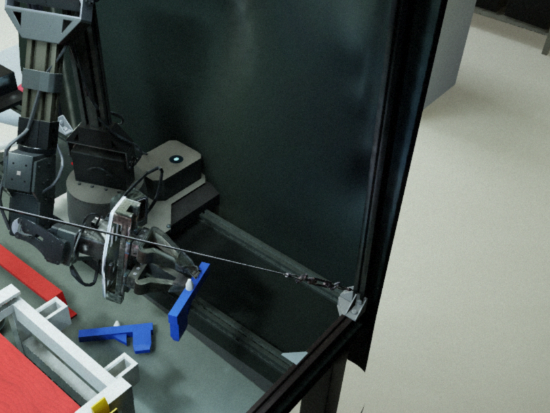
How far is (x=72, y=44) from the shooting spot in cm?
91.6

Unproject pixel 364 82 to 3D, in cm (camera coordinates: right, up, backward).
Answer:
(11.3, 15.6, -83.4)

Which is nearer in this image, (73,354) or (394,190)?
(73,354)

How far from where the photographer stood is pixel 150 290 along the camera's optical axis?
86.3cm

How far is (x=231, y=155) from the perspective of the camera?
1091 mm

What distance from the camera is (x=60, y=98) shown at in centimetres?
136.3

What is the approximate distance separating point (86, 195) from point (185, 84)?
25.7 centimetres

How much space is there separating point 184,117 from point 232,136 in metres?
0.144

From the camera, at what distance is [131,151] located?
1033mm

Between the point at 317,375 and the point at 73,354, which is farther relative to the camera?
the point at 317,375

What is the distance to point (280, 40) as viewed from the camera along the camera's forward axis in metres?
0.885

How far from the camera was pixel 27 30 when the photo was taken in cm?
80.9

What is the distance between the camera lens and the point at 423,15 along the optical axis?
743 mm

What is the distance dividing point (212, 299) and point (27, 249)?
1.076 ft

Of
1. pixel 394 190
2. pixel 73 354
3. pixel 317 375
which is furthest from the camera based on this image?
pixel 317 375

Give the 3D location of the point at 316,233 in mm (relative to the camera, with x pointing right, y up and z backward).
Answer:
(65, -42, -1028)

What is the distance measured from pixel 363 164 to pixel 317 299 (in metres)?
0.262
